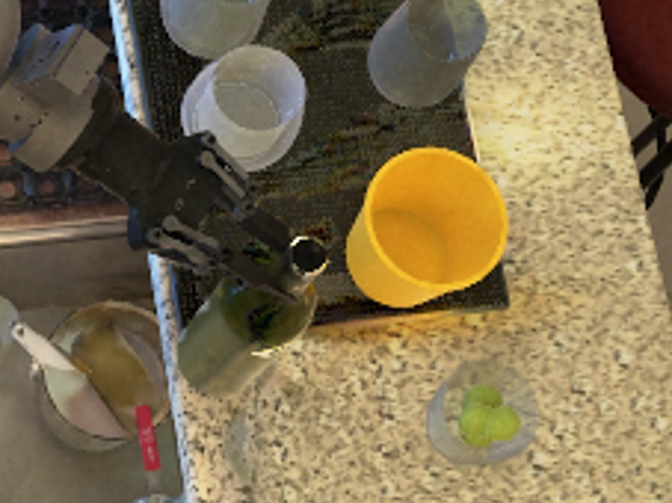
<question>How far is the orange plastic tub seen at (398, 235) from me, looking through this camera, in meters? Roughly is fine.</question>
<answer>1.6 m</answer>
<question>Is the green bottle seen at (256, 318) in excess of 2 m from the lens? (yes/no)</question>
<answer>no</answer>
<question>Report the depth value at the spot at (253, 315). Use meters. Roughly is fine.</question>
<answer>1.3 m</answer>
<question>Order the spot at (131, 190) and the spot at (454, 252) by distance to the camera: which is closest?</question>
<answer>the spot at (131, 190)</answer>
<question>The spot at (241, 374) — depth, in meters? Roughly is fine.</question>
<answer>1.4 m</answer>
<question>Judging from the image, how far is the green bottle seen at (256, 318) from the spot at (454, 252), in meters? Roughly is fine.</question>
<answer>0.3 m</answer>
<question>The spot at (253, 315) is how far from the orange plastic tub seen at (398, 235), in meters? Roughly is fine.</question>
<answer>0.3 m</answer>
<question>distance from the spot at (149, 377) to the spot at (362, 152), in meters? Roughly is fine.</question>
<answer>0.6 m</answer>
